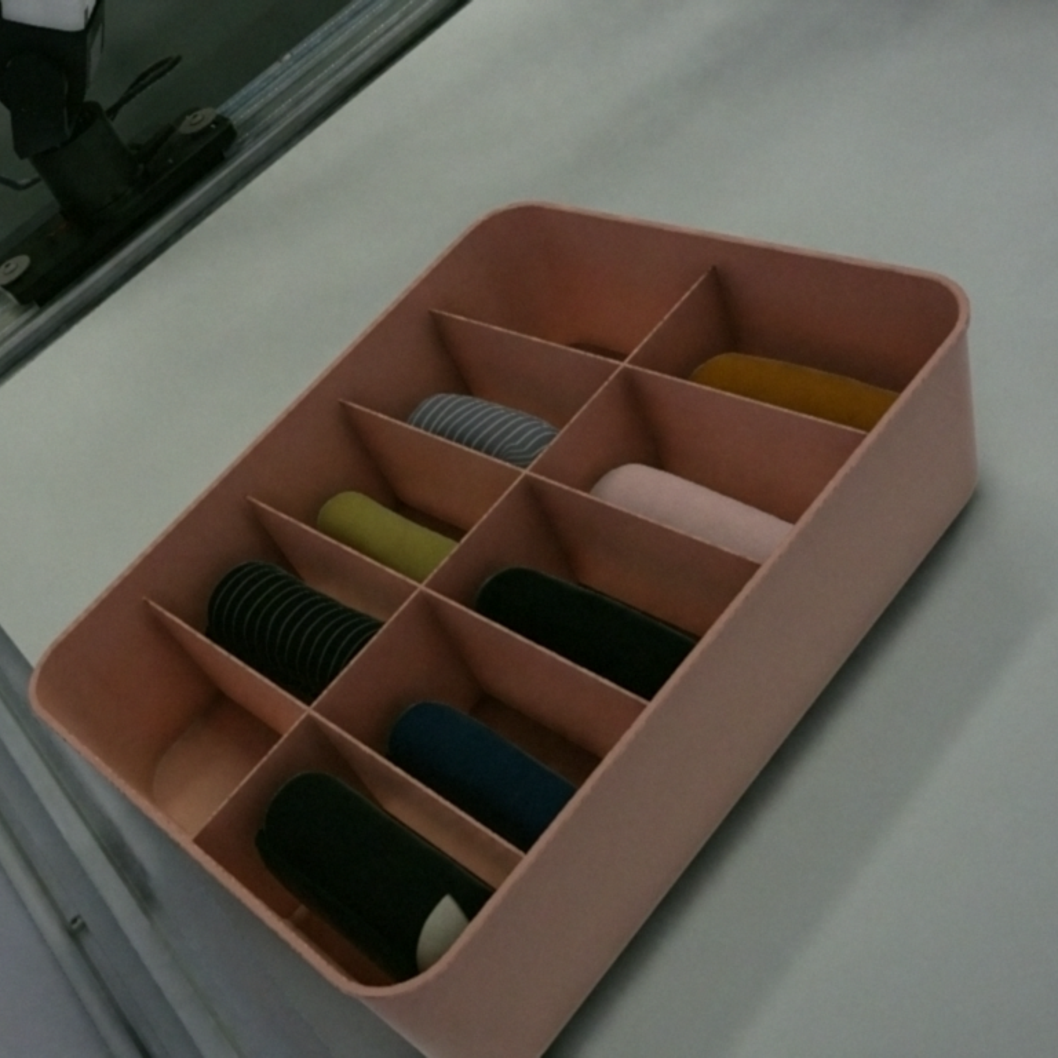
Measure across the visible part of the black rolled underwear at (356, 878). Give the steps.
Actual span ≈ 3.9 cm
Edge pixels: (323, 920), (400, 824)
Span in pixels = √((400 − 323)² + (920 − 824)²) = 123 px
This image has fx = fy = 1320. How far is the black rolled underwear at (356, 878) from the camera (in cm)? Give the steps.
Distance = focal length × actual span ÷ span in pixels = 1320 × 3.9 ÷ 123 = 41.9 cm
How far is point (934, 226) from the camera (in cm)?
58.5
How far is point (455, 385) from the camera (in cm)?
61.1
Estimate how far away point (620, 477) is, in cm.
50.5
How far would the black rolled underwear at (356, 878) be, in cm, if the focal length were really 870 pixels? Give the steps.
Distance = focal length × actual span ÷ span in pixels = 870 × 3.9 ÷ 123 = 27.6 cm
